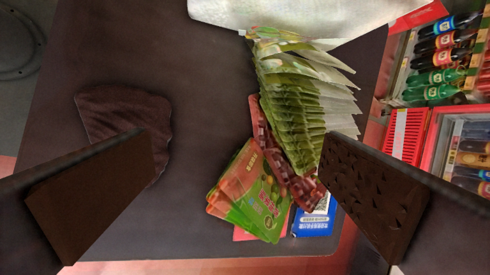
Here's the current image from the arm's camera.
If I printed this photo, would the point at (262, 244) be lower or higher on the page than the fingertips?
Lower.
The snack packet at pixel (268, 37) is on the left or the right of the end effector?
Right.
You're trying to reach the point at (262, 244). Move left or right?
Right.
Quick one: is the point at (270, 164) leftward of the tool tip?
No.
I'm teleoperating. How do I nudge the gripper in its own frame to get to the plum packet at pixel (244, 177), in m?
0.006 meters to the right / 0.100 meters down / 0.145 meters forward.
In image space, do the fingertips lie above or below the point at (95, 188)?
Above.
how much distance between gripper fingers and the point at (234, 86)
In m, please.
Approx. 0.234 meters.
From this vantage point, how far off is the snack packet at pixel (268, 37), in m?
Approx. 0.243 meters.
